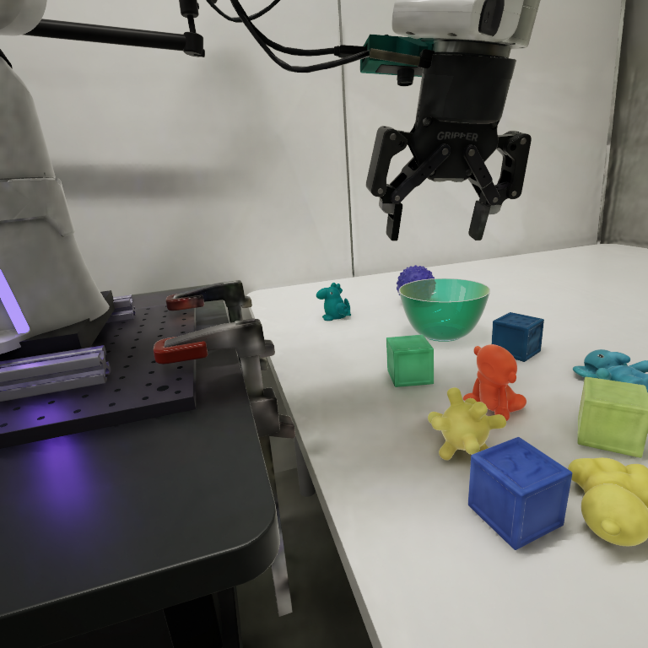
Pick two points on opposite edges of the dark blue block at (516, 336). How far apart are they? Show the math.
Physical size ~ 7.5 cm
Edge pixels: (491, 334), (541, 339)
Apparent size = sqrt((541 - 491)**2 + (339 - 334)**2) = 50 px
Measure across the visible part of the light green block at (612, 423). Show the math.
Physical size ~ 7.4 cm
Edge pixels: (608, 451), (620, 381)
Apparent size = sqrt((620 - 608)**2 + (451 - 381)**2) = 71 px
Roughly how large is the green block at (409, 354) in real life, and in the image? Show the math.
Physical size ~ 7.3 cm
Edge pixels: (408, 335), (412, 385)
Apparent size = sqrt((412 - 408)**2 + (385 - 335)**2) = 50 px
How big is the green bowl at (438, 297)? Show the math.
Physical size ~ 12.7 cm
Edge pixels: (404, 310), (484, 310)
Apparent size = 484 - 404 = 80 px
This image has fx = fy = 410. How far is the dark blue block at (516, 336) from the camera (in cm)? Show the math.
Depth = focal length * physical size / apparent size = 410 * 7.5 / 50 = 61.5 cm
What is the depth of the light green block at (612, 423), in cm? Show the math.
Depth = focal length * physical size / apparent size = 410 * 7.4 / 71 = 42.7 cm
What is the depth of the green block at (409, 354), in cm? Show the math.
Depth = focal length * physical size / apparent size = 410 * 7.3 / 50 = 59.9 cm
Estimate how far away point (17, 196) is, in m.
0.363
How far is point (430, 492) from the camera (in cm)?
38.2
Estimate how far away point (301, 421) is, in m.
0.509
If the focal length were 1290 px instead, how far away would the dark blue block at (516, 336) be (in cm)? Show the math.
Depth = focal length * physical size / apparent size = 1290 * 7.5 / 50 = 193.5 cm
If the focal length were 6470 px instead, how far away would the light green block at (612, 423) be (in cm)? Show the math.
Depth = focal length * physical size / apparent size = 6470 * 7.4 / 71 = 674.3 cm
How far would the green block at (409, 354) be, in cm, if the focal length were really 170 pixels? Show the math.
Depth = focal length * physical size / apparent size = 170 * 7.3 / 50 = 24.8 cm
